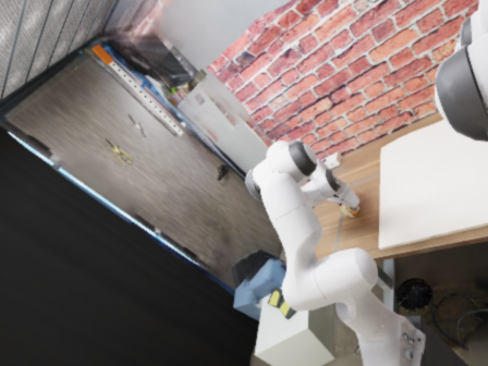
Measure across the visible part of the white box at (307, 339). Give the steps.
True size ≈ 50.6 cm
Edge pixels: (258, 332), (335, 344)
Apparent size = sqrt((335 - 258)^2 + (344 - 332)^2) = 78 px
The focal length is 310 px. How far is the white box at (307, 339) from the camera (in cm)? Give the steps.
Distance = focal length * true size / apparent size = 310 * 50.6 / 78 = 201.1 cm
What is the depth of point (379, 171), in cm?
147.7
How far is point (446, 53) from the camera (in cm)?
126.9
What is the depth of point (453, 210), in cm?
105.5
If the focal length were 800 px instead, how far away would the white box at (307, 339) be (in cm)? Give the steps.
Distance = focal length * true size / apparent size = 800 * 50.6 / 78 = 519.0 cm
